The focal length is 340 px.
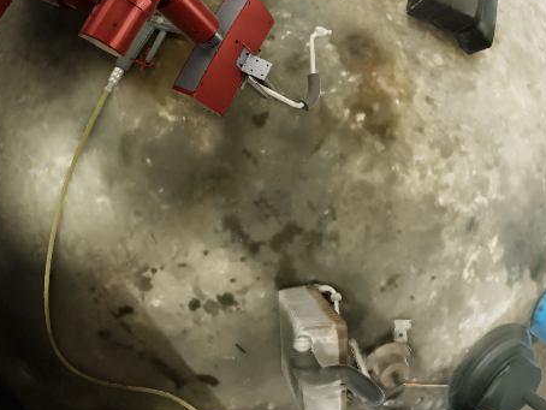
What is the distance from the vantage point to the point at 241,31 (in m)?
0.402

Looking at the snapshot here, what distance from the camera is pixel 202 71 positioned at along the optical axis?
39.1 cm

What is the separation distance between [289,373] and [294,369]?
0.231m

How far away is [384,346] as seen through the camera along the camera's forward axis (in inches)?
28.89

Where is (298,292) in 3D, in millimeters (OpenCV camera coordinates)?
(50, 180, 679)

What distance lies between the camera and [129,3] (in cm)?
25.6

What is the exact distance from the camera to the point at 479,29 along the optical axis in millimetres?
589

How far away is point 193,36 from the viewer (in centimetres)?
35.8

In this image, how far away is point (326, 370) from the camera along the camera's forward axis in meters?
0.458

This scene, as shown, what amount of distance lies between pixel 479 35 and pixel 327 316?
0.686 meters

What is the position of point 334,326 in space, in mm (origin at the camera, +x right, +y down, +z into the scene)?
(95, 196, 514)

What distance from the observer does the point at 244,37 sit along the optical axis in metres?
0.413

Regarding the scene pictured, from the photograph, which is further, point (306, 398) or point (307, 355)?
point (306, 398)

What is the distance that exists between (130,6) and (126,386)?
770 millimetres

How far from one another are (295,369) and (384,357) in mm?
394

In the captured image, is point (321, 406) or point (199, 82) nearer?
point (199, 82)

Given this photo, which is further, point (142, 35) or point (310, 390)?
point (142, 35)
